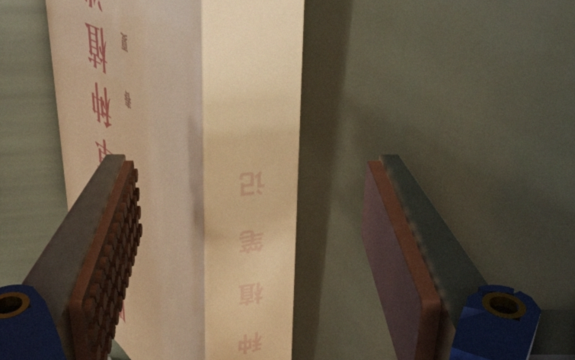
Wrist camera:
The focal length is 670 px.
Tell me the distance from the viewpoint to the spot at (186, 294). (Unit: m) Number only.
0.214
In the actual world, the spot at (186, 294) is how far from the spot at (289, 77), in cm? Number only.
8.5
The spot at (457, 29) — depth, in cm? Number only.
15.5
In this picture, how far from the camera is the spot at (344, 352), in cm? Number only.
21.6
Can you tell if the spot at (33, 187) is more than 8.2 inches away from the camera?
yes
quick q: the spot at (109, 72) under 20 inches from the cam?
yes
